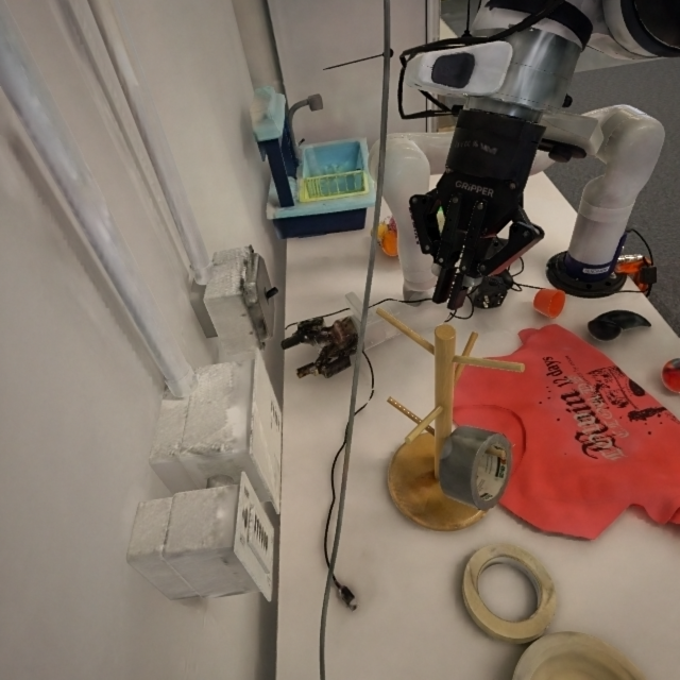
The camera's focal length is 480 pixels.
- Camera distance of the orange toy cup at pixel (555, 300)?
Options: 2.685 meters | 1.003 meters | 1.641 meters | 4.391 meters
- 1.003 meters
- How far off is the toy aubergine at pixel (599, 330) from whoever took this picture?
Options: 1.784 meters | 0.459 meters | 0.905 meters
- 0.905 meters
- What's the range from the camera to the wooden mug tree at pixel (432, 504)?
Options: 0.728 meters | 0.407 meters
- 0.728 meters
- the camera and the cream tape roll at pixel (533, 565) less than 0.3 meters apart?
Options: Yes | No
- No
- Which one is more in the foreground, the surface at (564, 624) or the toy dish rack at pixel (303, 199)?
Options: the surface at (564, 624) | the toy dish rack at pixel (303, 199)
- the surface at (564, 624)
